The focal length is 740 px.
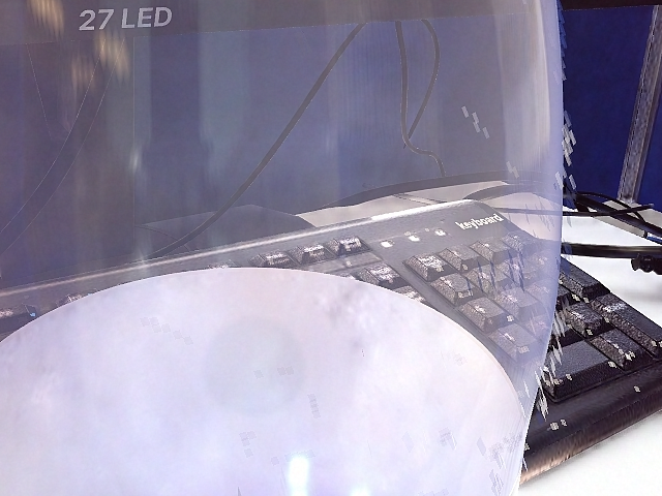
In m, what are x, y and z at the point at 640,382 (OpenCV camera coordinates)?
(0.119, 0.052, 0.285)

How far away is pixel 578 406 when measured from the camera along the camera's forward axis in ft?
0.883

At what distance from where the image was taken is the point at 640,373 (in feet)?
0.950

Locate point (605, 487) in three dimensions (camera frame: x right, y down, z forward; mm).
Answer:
(94, 82, 254)

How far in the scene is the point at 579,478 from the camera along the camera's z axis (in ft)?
0.844

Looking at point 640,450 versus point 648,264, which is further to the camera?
point 648,264

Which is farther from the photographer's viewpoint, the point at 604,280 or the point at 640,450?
the point at 604,280

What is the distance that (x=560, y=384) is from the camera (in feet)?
0.891

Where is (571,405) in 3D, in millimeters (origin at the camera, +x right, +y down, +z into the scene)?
(87, 57, 269)

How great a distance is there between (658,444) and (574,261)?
16.2 centimetres

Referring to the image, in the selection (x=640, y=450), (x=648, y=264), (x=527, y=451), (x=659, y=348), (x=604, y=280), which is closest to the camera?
(x=527, y=451)

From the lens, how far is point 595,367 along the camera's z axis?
28.1 cm

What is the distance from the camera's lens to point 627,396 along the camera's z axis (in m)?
0.279

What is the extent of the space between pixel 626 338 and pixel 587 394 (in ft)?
0.126

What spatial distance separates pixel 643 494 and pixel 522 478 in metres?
0.042

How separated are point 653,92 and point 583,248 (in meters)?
0.341

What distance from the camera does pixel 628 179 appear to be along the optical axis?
68.0cm

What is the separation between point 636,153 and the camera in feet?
2.191

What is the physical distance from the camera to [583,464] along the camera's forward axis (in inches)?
10.41

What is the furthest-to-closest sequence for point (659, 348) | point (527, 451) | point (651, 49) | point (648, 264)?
point (651, 49) > point (648, 264) > point (659, 348) > point (527, 451)

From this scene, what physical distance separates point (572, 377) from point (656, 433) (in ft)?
0.136

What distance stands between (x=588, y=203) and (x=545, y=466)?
317 millimetres

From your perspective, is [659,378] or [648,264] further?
[648,264]
